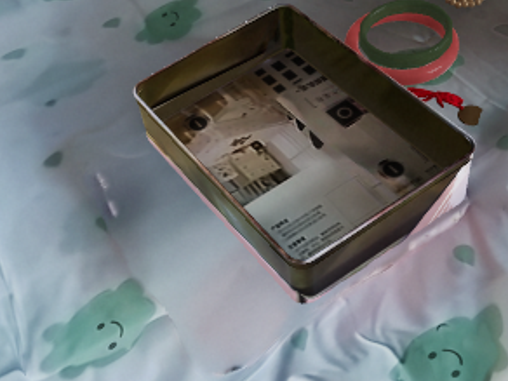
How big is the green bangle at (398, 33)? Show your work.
True span: about 6.8 cm
Edge pixels: (358, 33), (451, 33)
Span in pixels = 451 - 358 = 93 px
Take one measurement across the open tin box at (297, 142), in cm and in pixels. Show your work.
True span: about 15.7 cm
Edge pixels: (217, 216), (380, 69)
Span in pixels = sqrt((380 - 217)^2 + (216 - 69)^2) = 219 px
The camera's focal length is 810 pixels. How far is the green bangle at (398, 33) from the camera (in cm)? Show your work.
Distance from the camera = focal length * true span / span in pixels = 810 * 6.8 / 93 = 59.2 cm
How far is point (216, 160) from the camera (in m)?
0.60
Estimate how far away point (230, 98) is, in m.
0.64
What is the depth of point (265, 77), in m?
0.65
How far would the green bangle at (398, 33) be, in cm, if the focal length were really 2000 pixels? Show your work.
Distance from the camera = focal length * true span / span in pixels = 2000 * 6.8 / 93 = 146.2 cm
